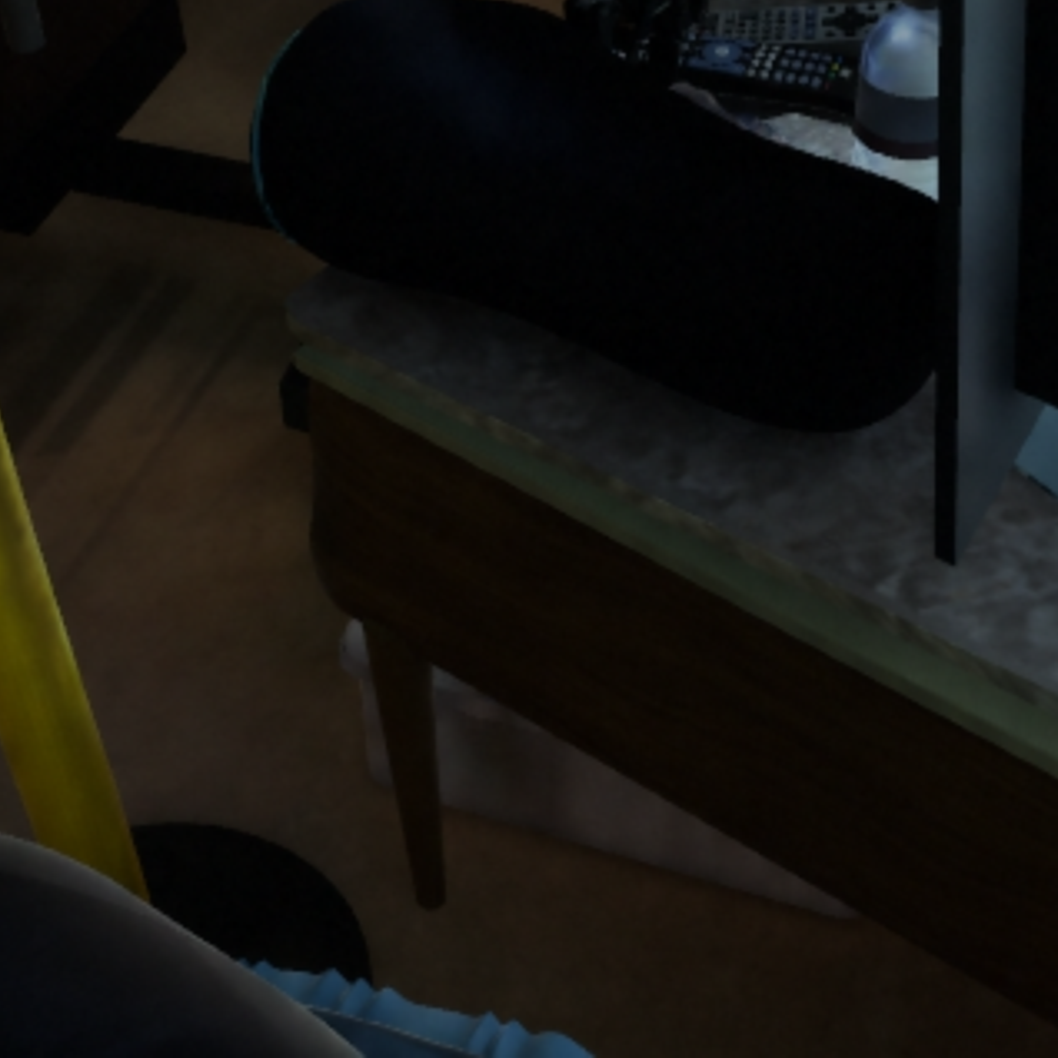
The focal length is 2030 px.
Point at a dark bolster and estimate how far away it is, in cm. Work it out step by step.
Location: (677, 284)
Opposite edges: (557, 335), (653, 76)
Apparent span = sqrt((653 - 557)**2 + (335 - 76)**2) = 276 px
Actual span ~ 15.2 cm
Depth = focal length * actual span / apparent span = 2030 * 15.2 / 276 = 111.8 cm
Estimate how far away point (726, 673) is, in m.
1.137
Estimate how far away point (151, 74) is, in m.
2.219
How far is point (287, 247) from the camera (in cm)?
222.2
